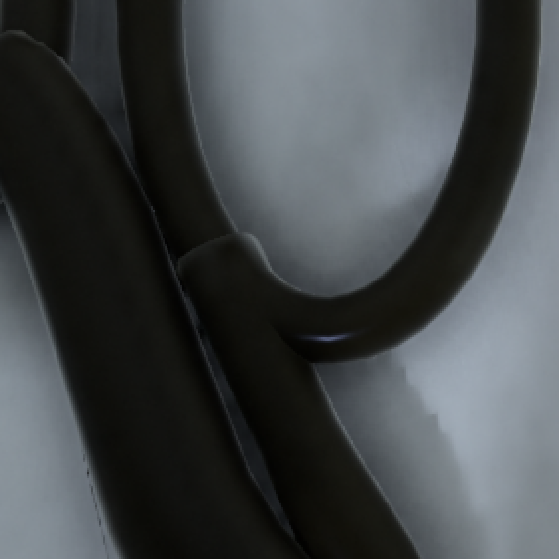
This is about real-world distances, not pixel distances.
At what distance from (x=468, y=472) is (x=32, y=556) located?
5.1 centimetres

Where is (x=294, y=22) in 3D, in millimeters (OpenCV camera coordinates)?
(2, -31, 100)

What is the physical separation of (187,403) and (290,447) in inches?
0.45

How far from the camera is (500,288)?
9.1 centimetres

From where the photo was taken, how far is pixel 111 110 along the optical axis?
0.10 metres

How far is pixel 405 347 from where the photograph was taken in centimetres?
9.1

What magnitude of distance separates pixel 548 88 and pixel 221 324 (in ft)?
0.17

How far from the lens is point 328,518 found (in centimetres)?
7.5

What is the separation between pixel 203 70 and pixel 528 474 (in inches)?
2.47

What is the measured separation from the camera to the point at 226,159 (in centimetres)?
9.7

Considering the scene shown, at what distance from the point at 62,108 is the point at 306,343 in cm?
3.7

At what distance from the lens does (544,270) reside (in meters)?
0.09

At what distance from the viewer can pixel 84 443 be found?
0.271 feet

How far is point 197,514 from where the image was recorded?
0.08 m

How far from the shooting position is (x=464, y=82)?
9.6cm

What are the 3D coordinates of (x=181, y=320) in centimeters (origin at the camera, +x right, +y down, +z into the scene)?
(-1.0, 0.4, 8.4)

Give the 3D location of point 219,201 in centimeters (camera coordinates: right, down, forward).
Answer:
(-0.6, -0.8, 8.8)
